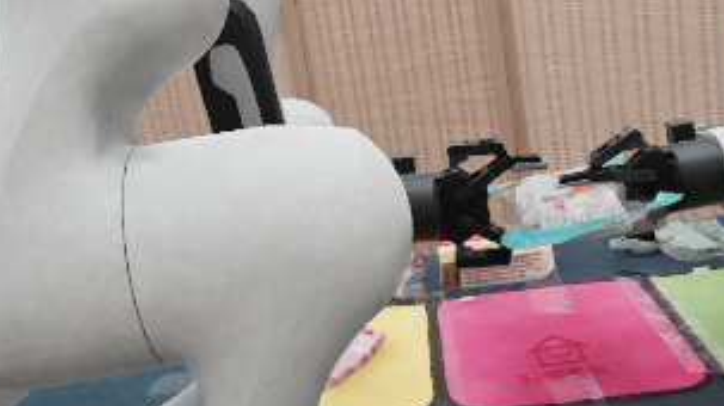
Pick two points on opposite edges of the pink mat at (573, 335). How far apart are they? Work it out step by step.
Real size: about 31.4 cm
Endpoints: (430, 352), (685, 323)
Size in pixels = sqrt((685 - 430)^2 + (352 - 323)^2) = 257 px
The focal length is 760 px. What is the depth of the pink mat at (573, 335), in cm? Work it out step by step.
Depth = focal length * real size / size in pixels = 760 * 31.4 / 257 = 92.9 cm
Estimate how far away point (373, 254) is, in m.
0.344
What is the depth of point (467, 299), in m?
1.090
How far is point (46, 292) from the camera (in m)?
0.327
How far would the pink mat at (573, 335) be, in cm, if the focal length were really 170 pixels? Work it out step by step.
Depth = focal length * real size / size in pixels = 170 * 31.4 / 257 = 20.8 cm
